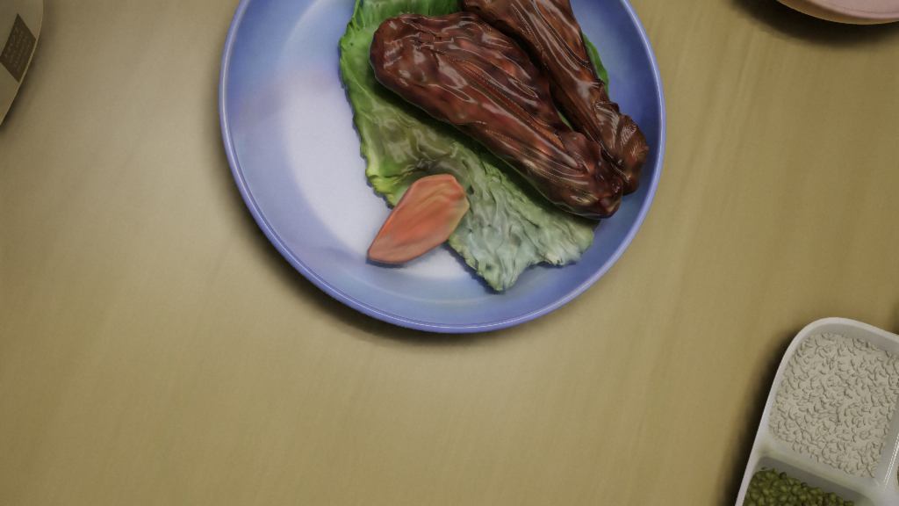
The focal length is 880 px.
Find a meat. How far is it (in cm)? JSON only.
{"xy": [447, 63], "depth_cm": 40.6}
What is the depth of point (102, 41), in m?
0.408
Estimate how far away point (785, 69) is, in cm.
48.8
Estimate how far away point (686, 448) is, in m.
0.453
